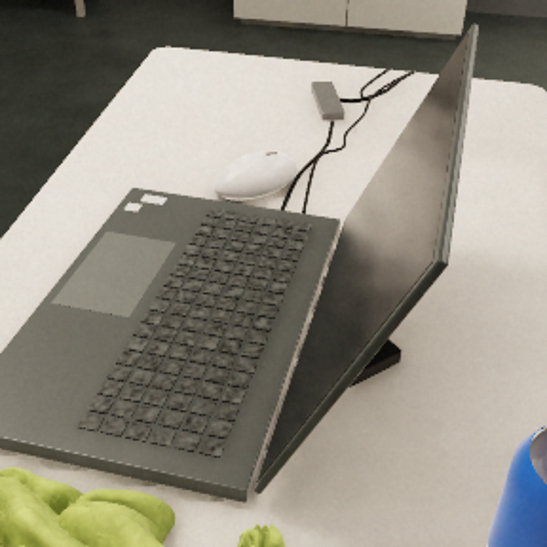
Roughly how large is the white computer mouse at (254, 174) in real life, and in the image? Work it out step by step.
True size ≈ 9.8 cm
Opposite edges: (212, 189), (293, 162)
Apparent size = √((293 - 212)² + (189 - 162)²) = 85 px
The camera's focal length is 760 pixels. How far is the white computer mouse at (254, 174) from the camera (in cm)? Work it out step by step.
Distance = focal length × true size / apparent size = 760 × 9.8 / 85 = 87.6 cm
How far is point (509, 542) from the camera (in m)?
0.371
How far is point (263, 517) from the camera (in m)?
0.518
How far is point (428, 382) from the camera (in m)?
0.624
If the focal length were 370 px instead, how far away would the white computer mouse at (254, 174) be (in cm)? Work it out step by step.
Distance = focal length × true size / apparent size = 370 × 9.8 / 85 = 42.7 cm
